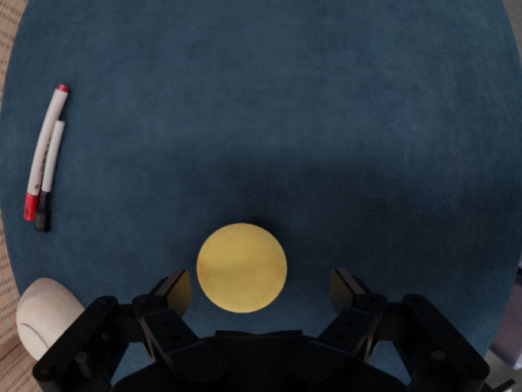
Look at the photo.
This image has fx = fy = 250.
Question: Compute the distance from the fingertips to the white marker at column 51, row 115. I need it in cm. Number only.
Answer: 24.0

Question: I need to line up with point column 455, row 280. How far sideways? I need it in cm. Number only. Use signs: + is right.
Answer: 22.0

Question: How far apart are the fingertips and point column 364, row 249? I need it in cm. Number only.
Answer: 10.9

Question: Tell me the along-axis distance from the gripper's tips to point column 455, row 280. I need it in cm. Number only.
Answer: 6.2

